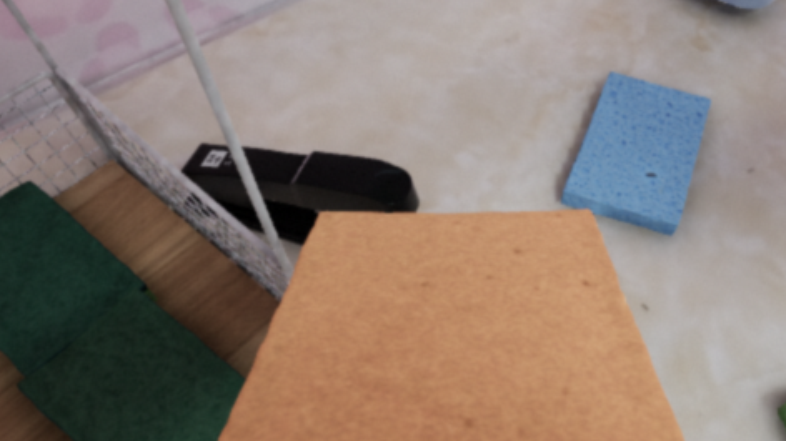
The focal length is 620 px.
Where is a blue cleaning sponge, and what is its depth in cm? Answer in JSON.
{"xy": [643, 143], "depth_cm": 41.5}
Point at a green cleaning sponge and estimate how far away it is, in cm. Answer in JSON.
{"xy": [57, 278], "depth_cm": 33.4}
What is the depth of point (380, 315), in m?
0.116
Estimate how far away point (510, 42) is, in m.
0.488
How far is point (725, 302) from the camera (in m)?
0.370
